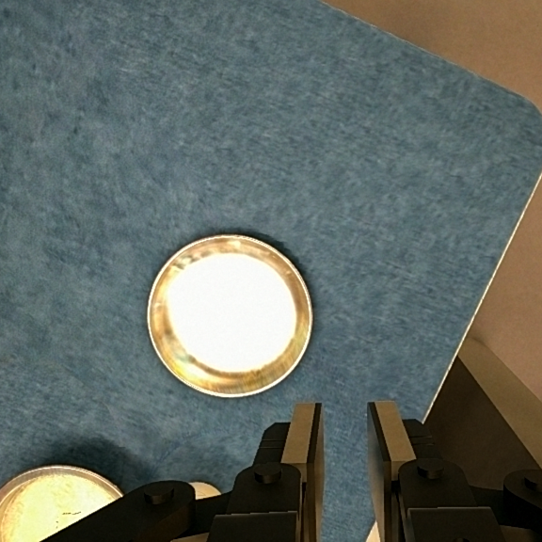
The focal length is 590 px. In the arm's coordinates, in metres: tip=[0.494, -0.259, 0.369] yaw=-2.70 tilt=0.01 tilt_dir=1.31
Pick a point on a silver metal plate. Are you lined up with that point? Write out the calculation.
Silver metal plate: pixel (202, 335)
Spot straight below the gripper: (337, 264)
Error right in the picture ≈ -0.119 m
Error up in the picture ≈ -0.060 m
Picture right, in the arm's axes = (cos(yaw), sin(yaw)) = (cos(-2.70), sin(-2.70)) = (-0.904, -0.427)
Picture up, in the arm's axes = (-sin(yaw), cos(yaw)) = (0.427, -0.904)
Move = error right × picture right + error up × picture up = -0.119 × (-0.904, -0.427) + (-0.060) × (0.427, -0.904) = (0.082, 0.105) m
New position = tip + move = (0.494, -0.259) + (0.082, 0.105) = (0.576, -0.154) m
Distance to move = √(0.082² + 0.105²) = 0.133 m
Lined up (within 0.02 m)? 0.133 ≥ 0.02, so no
